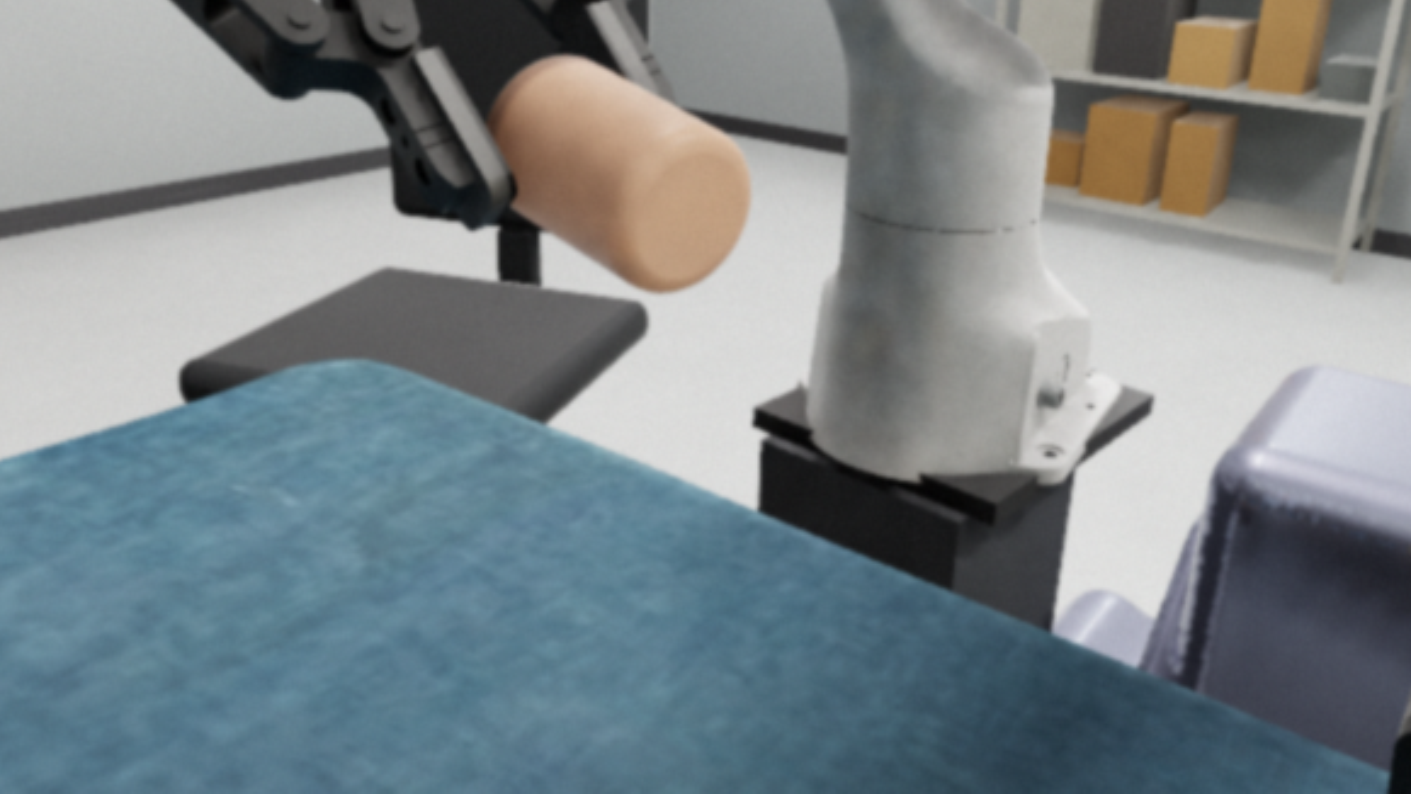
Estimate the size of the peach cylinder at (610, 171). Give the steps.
Physical size ≈ 6.4 cm
Endpoints: (493, 106), (737, 242)
Size in pixels = √((737 - 493)² + (242 - 106)²) = 279 px
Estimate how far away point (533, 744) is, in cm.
43.7
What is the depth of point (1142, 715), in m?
0.466
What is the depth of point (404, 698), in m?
0.460
